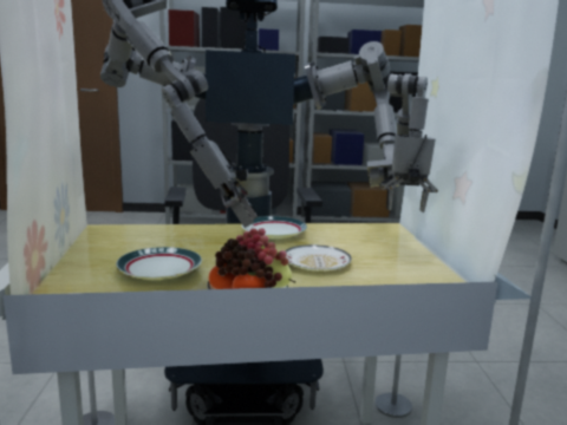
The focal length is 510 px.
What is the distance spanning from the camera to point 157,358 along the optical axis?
1.045 meters

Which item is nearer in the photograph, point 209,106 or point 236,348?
point 236,348

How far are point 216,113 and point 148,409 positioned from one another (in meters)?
1.109

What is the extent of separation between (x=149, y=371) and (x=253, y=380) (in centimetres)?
67.1

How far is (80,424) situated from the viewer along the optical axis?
1130 mm

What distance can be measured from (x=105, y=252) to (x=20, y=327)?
1.243 feet

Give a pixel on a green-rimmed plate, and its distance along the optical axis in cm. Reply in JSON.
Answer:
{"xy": [181, 260], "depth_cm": 128.5}

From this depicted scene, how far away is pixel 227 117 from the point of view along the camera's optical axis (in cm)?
160.0

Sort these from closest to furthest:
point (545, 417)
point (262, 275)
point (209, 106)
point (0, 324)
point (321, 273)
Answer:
point (262, 275), point (321, 273), point (209, 106), point (545, 417), point (0, 324)

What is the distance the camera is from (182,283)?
1.163 metres

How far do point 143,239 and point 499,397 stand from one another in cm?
152.0

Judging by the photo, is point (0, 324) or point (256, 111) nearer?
point (256, 111)

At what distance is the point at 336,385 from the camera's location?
2.057 m

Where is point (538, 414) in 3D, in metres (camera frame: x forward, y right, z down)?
(1.903, 0.964, 0.768)

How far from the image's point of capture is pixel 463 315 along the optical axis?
1114 millimetres

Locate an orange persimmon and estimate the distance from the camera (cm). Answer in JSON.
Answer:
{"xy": [248, 279], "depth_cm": 104.8}

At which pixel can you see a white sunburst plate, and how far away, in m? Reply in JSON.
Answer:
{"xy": [320, 257], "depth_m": 1.344}

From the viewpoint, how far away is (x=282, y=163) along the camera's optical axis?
2459mm

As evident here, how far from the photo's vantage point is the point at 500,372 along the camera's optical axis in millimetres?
2176

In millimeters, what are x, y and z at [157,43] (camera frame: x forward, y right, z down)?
(1129, -276, -373)
